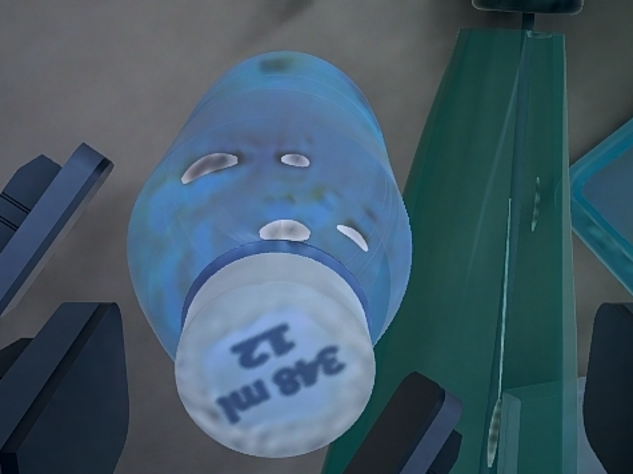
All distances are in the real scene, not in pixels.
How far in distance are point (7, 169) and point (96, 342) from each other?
0.161m

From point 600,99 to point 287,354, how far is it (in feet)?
0.534

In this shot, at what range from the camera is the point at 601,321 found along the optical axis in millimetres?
102

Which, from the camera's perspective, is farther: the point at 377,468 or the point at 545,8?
the point at 545,8

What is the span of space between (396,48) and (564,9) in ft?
0.169

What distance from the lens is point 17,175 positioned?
14.4 cm

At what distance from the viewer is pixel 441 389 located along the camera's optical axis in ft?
0.541

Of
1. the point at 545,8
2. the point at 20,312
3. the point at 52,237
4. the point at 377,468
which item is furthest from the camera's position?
the point at 20,312

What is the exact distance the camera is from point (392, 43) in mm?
224

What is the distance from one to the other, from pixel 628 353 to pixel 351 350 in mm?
38

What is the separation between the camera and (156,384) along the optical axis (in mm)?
258

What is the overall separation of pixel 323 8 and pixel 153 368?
0.432 ft

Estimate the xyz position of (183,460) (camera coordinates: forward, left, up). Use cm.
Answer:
(26.7, 4.8, -8.0)

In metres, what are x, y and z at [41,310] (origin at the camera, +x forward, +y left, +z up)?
(0.248, 0.092, -0.025)

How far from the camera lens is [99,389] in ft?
0.304

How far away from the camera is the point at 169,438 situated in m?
0.264

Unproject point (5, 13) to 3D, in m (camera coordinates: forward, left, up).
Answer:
(0.218, 0.092, 0.066)

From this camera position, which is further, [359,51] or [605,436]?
[359,51]

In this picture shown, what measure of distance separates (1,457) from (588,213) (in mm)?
187

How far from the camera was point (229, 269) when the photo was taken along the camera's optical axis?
0.117 metres

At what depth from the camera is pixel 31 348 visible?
0.086 metres

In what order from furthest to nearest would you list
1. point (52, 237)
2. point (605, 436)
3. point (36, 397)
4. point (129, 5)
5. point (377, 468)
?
point (129, 5)
point (377, 468)
point (52, 237)
point (605, 436)
point (36, 397)

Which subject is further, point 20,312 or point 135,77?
point 20,312
